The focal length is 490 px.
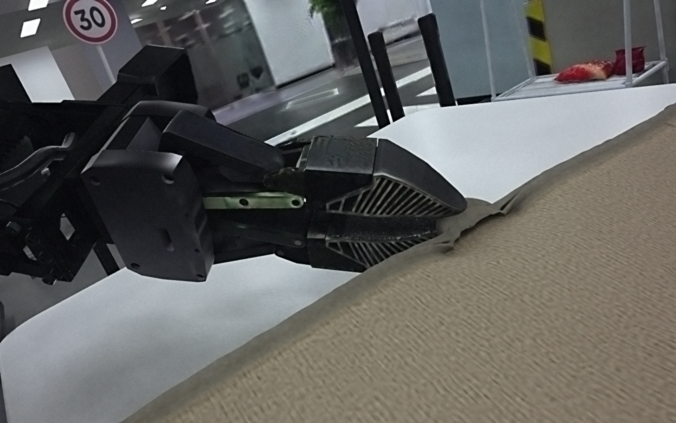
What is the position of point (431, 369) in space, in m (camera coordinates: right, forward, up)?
(0.031, 0.162, -0.053)

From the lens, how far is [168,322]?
35.9 centimetres

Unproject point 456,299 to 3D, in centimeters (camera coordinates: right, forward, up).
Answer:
(4.5, 18.5, -3.4)

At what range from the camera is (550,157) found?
0.41m

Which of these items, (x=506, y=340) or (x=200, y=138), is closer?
(x=506, y=340)

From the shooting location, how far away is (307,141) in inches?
9.23

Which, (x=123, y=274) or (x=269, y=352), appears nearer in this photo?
(x=269, y=352)

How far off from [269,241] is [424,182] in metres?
0.09

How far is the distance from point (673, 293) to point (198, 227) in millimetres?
200

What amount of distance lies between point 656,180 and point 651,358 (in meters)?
0.12

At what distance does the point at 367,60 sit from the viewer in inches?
77.29

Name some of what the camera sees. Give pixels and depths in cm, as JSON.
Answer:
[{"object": "rolling cart", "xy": [537, 88], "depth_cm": 201.0}, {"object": "post", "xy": [437, 68], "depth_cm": 204.6}]

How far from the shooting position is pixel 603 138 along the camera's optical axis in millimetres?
407

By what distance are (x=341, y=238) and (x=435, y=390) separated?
0.344 ft

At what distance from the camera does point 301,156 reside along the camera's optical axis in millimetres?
231

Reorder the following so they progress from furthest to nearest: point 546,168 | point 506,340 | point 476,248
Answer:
point 546,168 > point 476,248 > point 506,340

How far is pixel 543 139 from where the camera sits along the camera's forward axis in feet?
1.48

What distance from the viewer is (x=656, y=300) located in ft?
0.57
